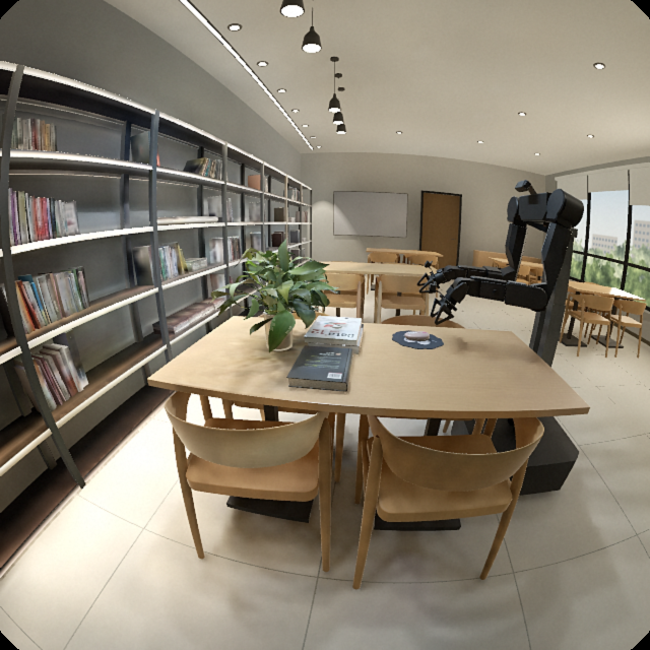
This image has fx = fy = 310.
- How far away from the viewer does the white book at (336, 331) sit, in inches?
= 45.7
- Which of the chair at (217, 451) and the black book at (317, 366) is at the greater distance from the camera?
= black book
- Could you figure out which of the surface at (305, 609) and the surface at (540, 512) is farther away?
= surface at (540, 512)
